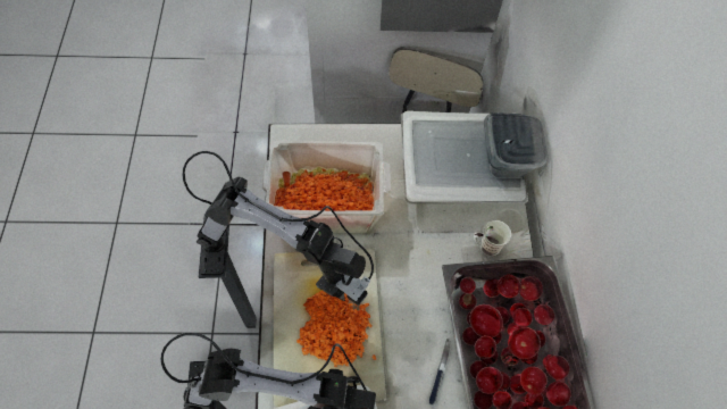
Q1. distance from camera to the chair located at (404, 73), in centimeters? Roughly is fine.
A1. 239 cm

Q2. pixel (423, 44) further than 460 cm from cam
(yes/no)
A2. no

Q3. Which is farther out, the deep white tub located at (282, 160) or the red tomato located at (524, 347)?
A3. the deep white tub

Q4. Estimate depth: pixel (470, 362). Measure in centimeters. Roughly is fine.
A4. 172 cm

